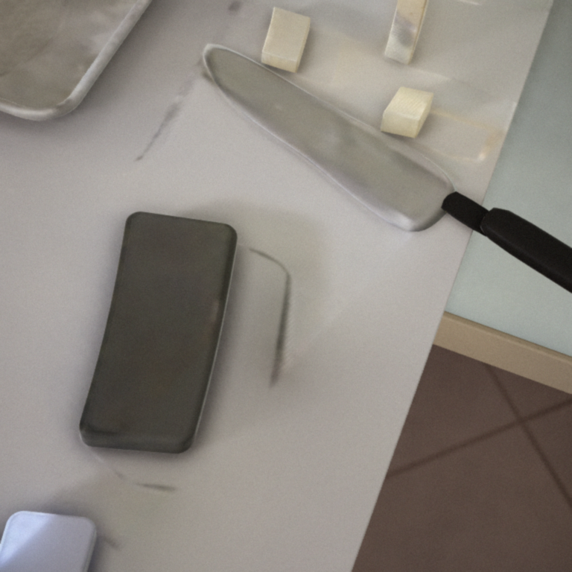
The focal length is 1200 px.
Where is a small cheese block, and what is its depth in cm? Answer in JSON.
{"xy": [293, 43], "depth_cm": 84.7}
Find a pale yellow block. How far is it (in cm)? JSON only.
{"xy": [401, 23], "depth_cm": 83.2}
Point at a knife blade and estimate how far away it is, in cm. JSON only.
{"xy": [419, 185], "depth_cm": 80.2}
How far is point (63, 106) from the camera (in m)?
0.781
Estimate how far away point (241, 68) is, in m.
0.844
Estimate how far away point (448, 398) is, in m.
1.579
